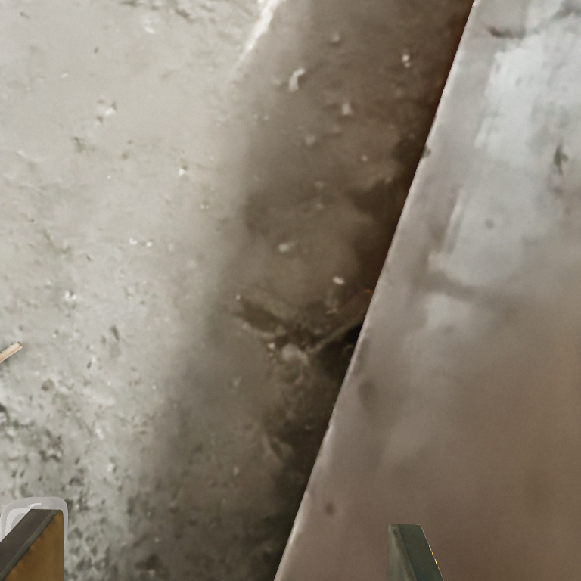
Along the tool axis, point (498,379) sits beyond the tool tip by 39cm.
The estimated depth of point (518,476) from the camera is 53cm.
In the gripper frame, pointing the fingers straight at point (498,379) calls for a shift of 18cm right and 6cm down.
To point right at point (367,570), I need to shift 7cm right and 20cm down.
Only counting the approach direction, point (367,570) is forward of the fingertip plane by 34cm.
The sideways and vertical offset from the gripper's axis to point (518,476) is 19cm right and 13cm down.
